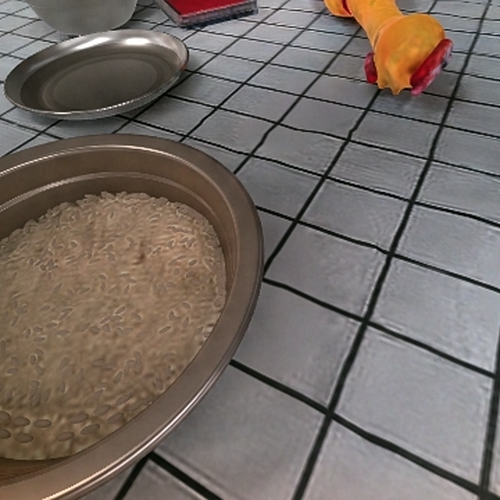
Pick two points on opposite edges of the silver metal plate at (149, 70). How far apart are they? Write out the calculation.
True size ≈ 13.9 cm
Opposite edges: (4, 94), (188, 57)
Apparent size = √((188 − 4)² + (94 − 57)²) = 188 px
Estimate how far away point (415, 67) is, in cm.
21.1
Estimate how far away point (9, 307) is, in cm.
12.5
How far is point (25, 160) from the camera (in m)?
0.141
